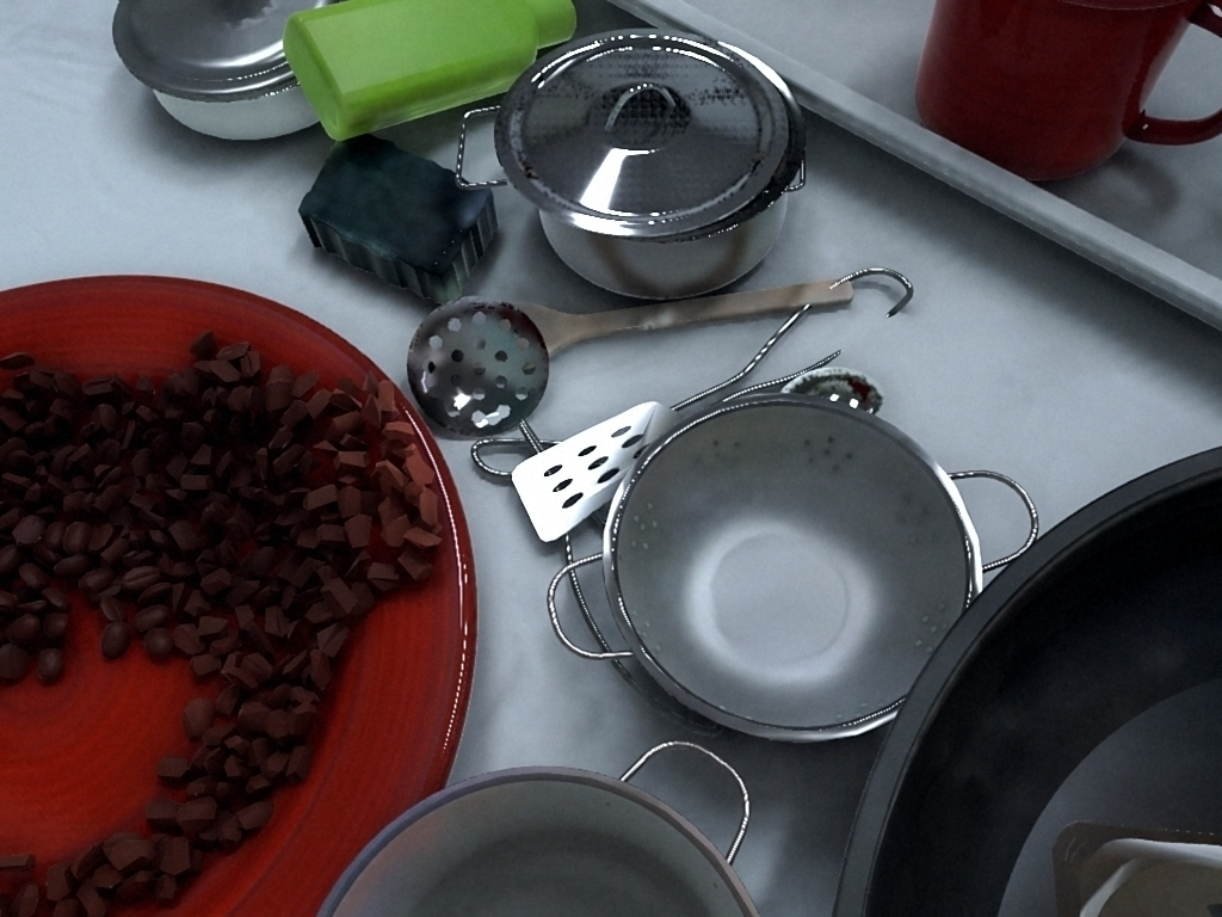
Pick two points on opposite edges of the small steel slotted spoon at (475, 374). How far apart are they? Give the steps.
Actual span ≈ 4.6 cm
Opposite edges: (407, 372), (548, 377)
Span in pixels = √((548 − 407)² + (377 − 372)²) = 141 px
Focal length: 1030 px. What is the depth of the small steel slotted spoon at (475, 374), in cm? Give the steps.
Distance = focal length × actual span ÷ span in pixels = 1030 × 4.6 ÷ 141 = 33.6 cm
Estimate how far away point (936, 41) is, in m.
0.357
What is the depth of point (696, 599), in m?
0.295
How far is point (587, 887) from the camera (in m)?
0.268
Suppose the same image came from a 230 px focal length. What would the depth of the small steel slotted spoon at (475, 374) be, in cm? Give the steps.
Distance = focal length × actual span ÷ span in pixels = 230 × 4.6 ÷ 141 = 7.5 cm
